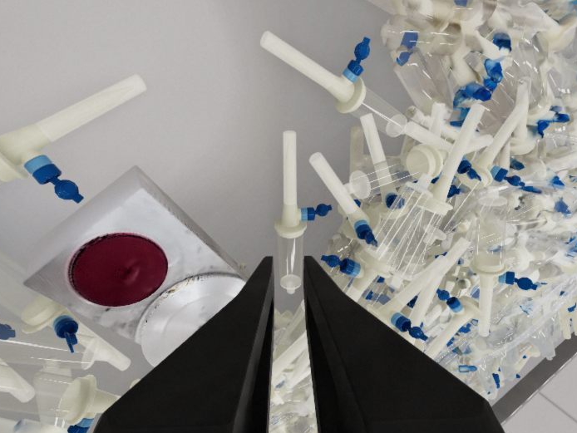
Can you tell if the drip chamber at x=292, y=216 is more than 9.9 centimetres away from the camera? (Y/N)
Y
How much depth separates the spot at x=41, y=264 from the spot at x=459, y=310?
8.9 centimetres
in the picture how much farther away the spot at x=123, y=242 is than the spot at x=245, y=396
5.9 centimetres
Which sits further from the lens, the silver press fixture at x=159, y=295 or the spot at x=341, y=83?
the spot at x=341, y=83
What depth does the camera see the spot at x=458, y=228 at?
20.1 centimetres
What is the depth value of the spot at x=115, y=236?
10.8 centimetres
